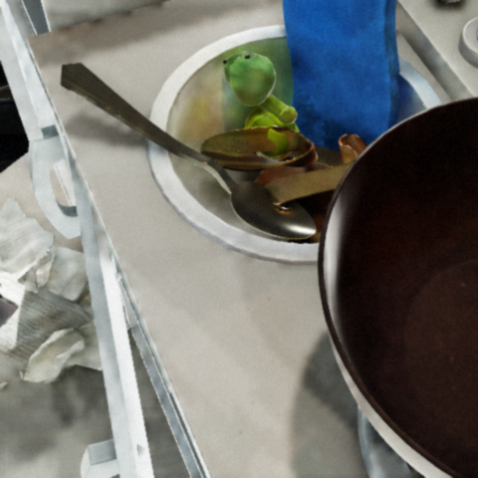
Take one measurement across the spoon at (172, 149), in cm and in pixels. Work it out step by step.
True span ≈ 14.8 cm
Edge pixels: (60, 77), (308, 236)
Span in the image = √((308 − 60)² + (236 − 77)²) = 295 px
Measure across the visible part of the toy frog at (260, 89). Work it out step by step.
True span ≈ 2.2 cm
Edge pixels: (240, 100), (274, 83)
Span in the image = √((274 − 240)² + (100 − 83)²) = 38 px
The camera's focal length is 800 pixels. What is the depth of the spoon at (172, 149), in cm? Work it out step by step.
Depth = focal length × true span / span in the image = 800 × 14.8 / 295 = 40.1 cm
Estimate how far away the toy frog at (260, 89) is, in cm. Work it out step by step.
Depth = focal length × true span / span in the image = 800 × 2.2 / 38 = 46.3 cm
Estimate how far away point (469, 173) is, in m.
0.35
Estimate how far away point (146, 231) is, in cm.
38.7
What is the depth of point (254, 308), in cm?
36.9
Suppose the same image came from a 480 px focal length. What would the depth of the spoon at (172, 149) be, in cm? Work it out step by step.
Depth = focal length × true span / span in the image = 480 × 14.8 / 295 = 24.1 cm
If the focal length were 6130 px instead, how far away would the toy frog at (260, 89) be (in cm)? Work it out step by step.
Depth = focal length × true span / span in the image = 6130 × 2.2 / 38 = 354.9 cm
